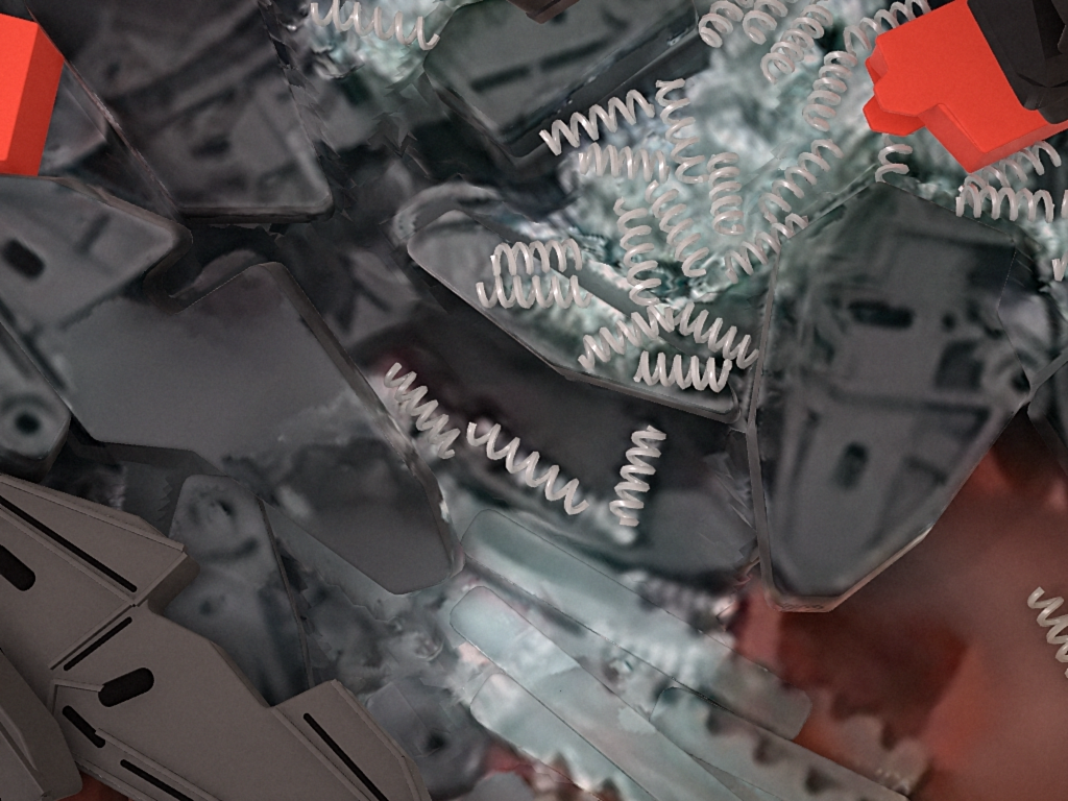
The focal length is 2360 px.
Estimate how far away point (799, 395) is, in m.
0.441
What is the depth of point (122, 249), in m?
0.455
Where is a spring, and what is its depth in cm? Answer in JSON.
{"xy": [799, 57], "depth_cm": 46.7}
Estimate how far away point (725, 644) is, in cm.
46.1
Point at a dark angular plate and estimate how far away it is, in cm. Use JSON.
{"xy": [275, 406], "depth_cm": 45.1}
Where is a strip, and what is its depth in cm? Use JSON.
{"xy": [601, 599], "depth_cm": 46.3}
